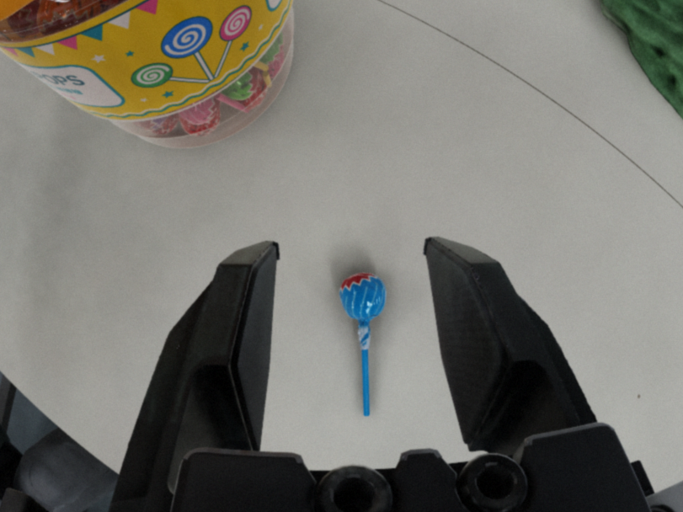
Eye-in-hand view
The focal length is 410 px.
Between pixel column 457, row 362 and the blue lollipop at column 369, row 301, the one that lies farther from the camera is the blue lollipop at column 369, row 301.
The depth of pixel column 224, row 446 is 6.3 cm.
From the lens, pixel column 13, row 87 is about 25.0 cm away.
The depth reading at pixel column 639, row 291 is 25.2 cm.
